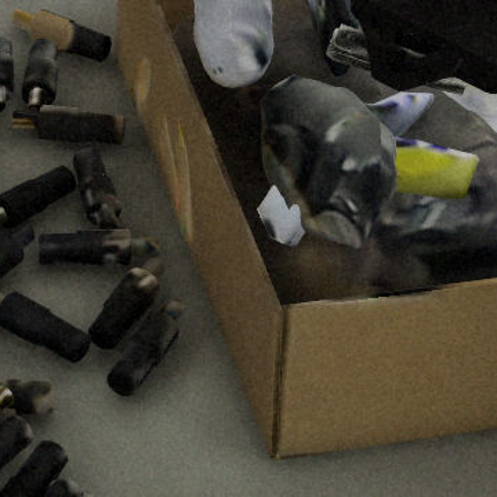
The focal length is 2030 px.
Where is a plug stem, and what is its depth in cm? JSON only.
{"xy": [155, 333], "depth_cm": 90.6}
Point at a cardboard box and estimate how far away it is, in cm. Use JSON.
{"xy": [308, 352], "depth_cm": 83.4}
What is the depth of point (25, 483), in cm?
83.1
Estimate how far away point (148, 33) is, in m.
1.010
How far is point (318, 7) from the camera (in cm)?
98.3
